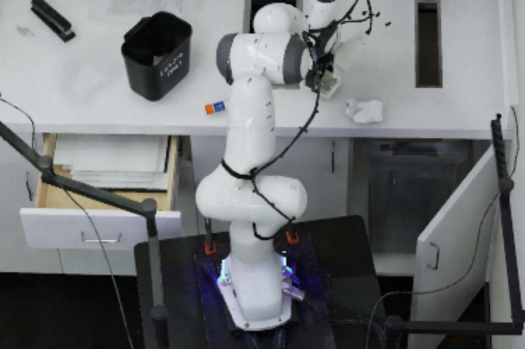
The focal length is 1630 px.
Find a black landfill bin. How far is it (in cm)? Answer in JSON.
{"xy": [155, 36], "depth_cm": 442.6}
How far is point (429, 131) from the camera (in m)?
4.294
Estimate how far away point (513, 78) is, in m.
4.236
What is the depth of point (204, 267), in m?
4.141
